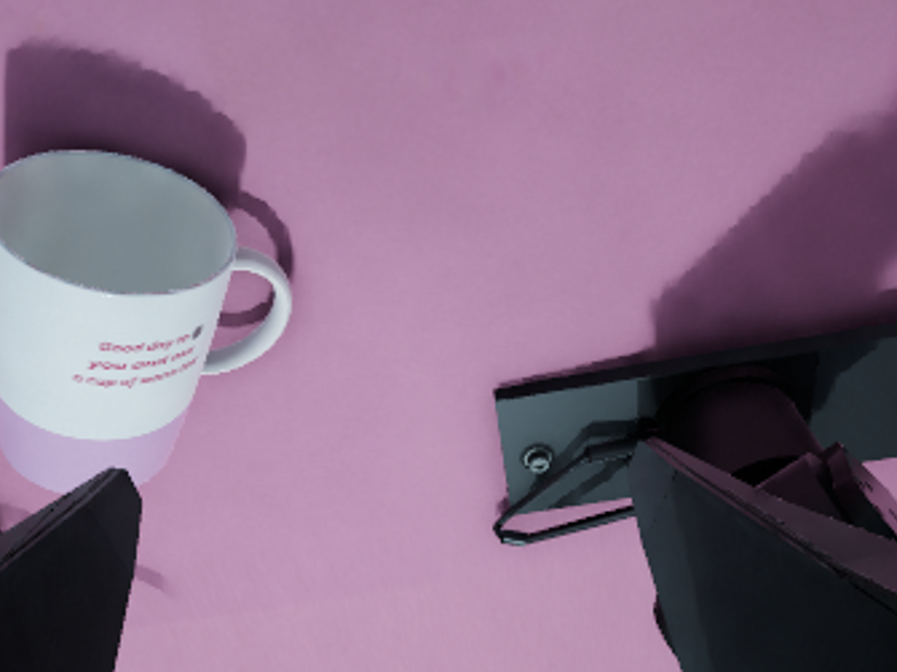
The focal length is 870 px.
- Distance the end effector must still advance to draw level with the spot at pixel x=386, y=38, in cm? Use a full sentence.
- The spot at pixel x=386, y=38 lies ahead of the gripper tips, along the gripper axis, by 20.2 centimeters.
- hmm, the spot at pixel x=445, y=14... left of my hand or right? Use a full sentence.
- The lateral correction needed for the spot at pixel x=445, y=14 is to the right.
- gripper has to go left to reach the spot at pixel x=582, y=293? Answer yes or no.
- No.
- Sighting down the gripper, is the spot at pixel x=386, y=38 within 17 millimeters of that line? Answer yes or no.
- No.
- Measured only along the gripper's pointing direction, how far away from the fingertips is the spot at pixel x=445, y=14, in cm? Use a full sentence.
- Projected onto the approach axis, the distance from the fingertips to the spot at pixel x=445, y=14 comes to 20.5 centimeters.
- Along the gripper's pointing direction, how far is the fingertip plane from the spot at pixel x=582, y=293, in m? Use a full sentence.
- Along the tool axis, the spot at pixel x=582, y=293 sits beyond the tool tip by 0.177 meters.
